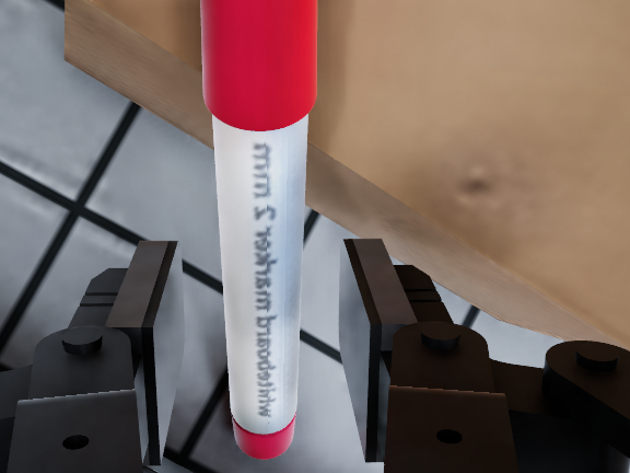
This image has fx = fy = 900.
For this image, determine the depth of the spot at (240, 152).
(1) 60 mm
(2) 130 mm
(2) 130 mm

For this image, determine the depth of the spot at (502, 233).
(1) 37 mm
(2) 75 mm
(3) 152 mm
(3) 152 mm

For this image, determine the depth of the spot at (117, 399).
(1) 92 mm
(2) 133 mm
(1) 92 mm

For this image, determine the depth of the spot at (541, 44).
(1) 129 mm
(2) 228 mm
(3) 401 mm
(1) 129 mm

For this image, determine the depth of the spot at (268, 233).
(1) 143 mm
(2) 77 mm
(1) 143 mm

